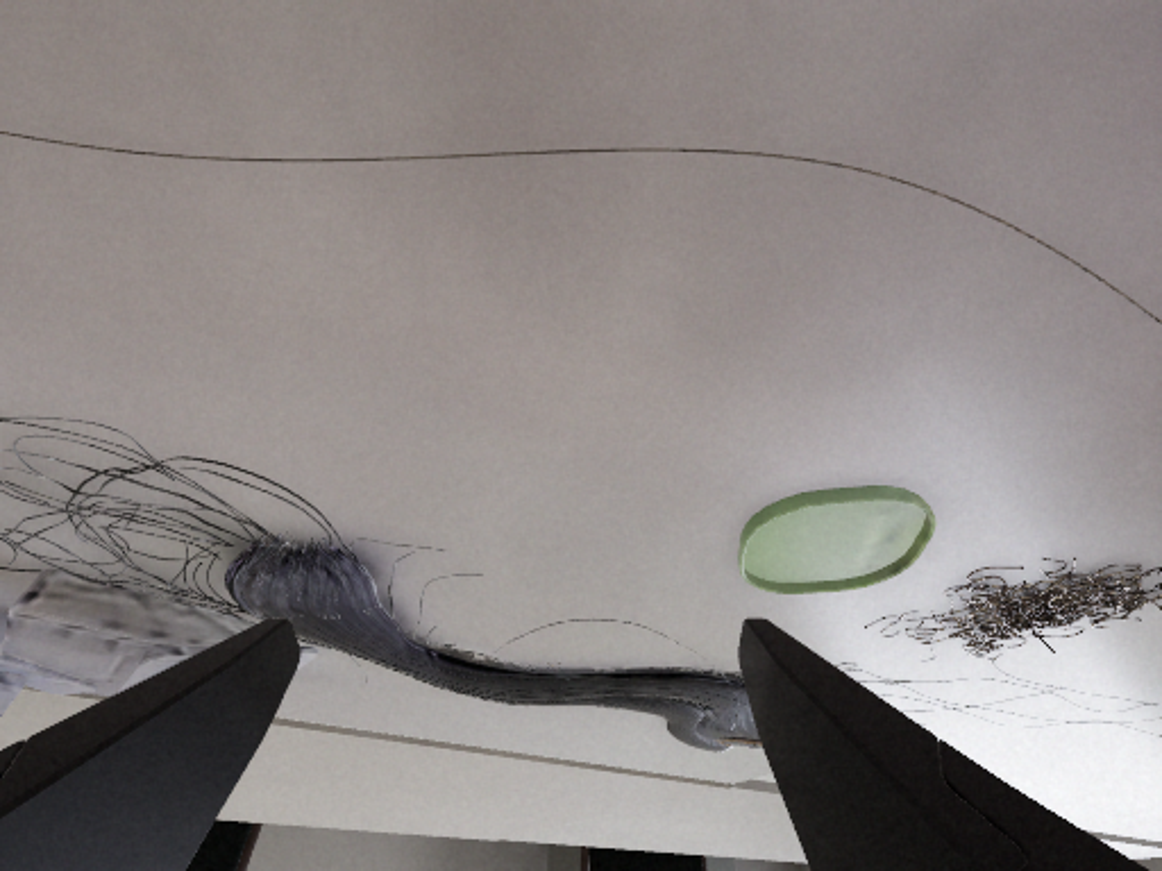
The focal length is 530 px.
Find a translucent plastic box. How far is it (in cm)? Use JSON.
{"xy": [110, 620], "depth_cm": 22.4}
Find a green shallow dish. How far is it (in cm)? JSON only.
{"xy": [874, 516], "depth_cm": 18.5}
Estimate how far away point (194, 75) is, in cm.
9.2
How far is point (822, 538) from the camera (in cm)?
19.6
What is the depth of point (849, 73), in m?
0.091
